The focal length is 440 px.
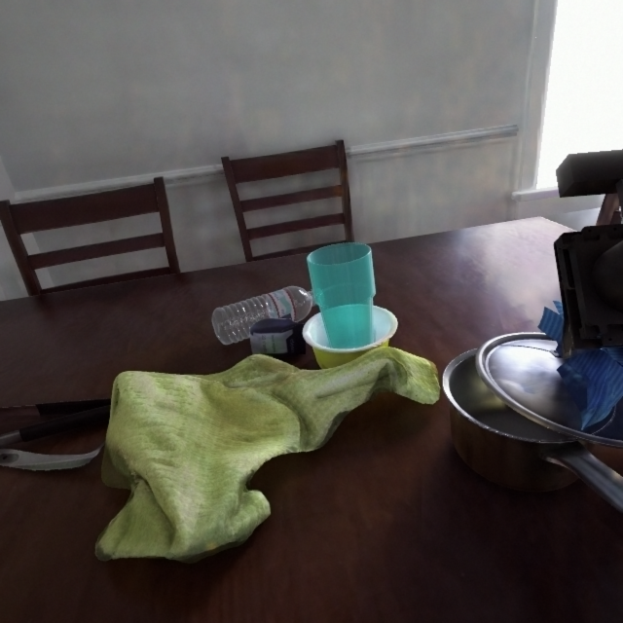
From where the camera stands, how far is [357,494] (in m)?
0.439

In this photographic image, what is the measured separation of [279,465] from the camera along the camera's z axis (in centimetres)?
48.4

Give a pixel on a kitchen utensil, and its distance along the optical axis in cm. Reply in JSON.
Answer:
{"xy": [47, 462], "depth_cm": 51.6}

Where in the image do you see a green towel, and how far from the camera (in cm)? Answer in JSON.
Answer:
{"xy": [196, 513], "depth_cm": 36.8}

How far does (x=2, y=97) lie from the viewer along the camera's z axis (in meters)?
1.354

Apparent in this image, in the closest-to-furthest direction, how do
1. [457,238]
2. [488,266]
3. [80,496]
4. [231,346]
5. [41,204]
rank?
[80,496] < [231,346] < [488,266] < [457,238] < [41,204]

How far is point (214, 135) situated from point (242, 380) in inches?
46.22

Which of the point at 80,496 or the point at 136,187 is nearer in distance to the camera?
the point at 80,496

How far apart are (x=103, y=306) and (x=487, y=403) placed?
0.783 metres

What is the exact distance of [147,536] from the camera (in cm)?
36.7

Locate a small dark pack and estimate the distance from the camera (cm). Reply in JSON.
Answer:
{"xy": [269, 331], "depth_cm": 65.9}

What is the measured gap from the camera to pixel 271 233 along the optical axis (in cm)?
153.8

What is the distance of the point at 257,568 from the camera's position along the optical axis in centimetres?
38.2

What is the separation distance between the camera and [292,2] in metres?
1.347

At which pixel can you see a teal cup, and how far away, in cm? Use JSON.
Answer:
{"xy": [337, 275], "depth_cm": 55.3}

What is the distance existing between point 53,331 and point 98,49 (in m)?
0.973

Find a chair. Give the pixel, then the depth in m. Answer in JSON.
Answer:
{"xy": [298, 157], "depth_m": 1.500}

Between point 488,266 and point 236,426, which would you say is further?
point 488,266

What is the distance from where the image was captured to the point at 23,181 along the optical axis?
1.463 metres

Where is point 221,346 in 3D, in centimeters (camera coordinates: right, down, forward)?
(-15.0, 5.8, 73.3)

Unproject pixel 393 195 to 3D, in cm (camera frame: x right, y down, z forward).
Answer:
(30.9, -43.7, 165.1)

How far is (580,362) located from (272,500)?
1.070 feet
